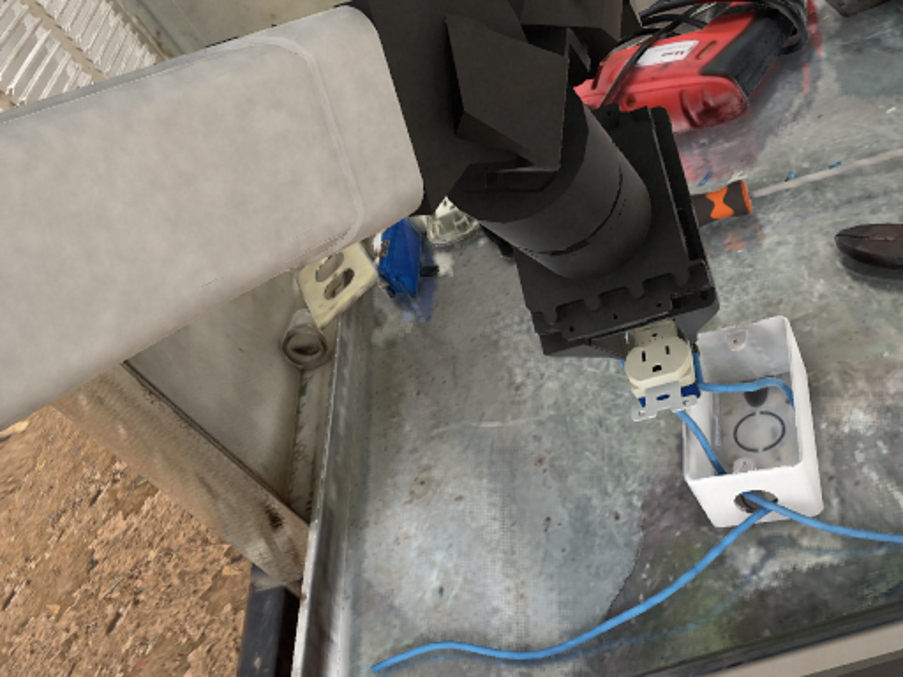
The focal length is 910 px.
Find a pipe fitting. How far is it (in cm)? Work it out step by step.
Location: (309, 348)
Endpoints: (292, 322), (313, 363)
Apparent size = √((313 - 292)² + (363 - 322)²) = 46 px
Real size ≈ 4.1 cm
Distance = focal length × real size / apparent size = 910 × 4.1 / 46 = 81.1 cm
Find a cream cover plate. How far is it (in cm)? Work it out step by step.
Location: (316, 300)
Endpoints: (306, 303), (370, 258)
Apparent size = √((370 - 306)² + (303 - 258)²) = 78 px
Real size ≈ 7.3 cm
Distance = focal length × real size / apparent size = 910 × 7.3 / 78 = 85.2 cm
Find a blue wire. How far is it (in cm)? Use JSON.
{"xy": [826, 528], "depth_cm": 44.8}
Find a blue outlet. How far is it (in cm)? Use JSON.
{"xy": [397, 267], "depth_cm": 77.5}
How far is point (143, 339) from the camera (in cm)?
19.0
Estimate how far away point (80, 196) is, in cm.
17.7
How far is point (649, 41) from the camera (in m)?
0.750
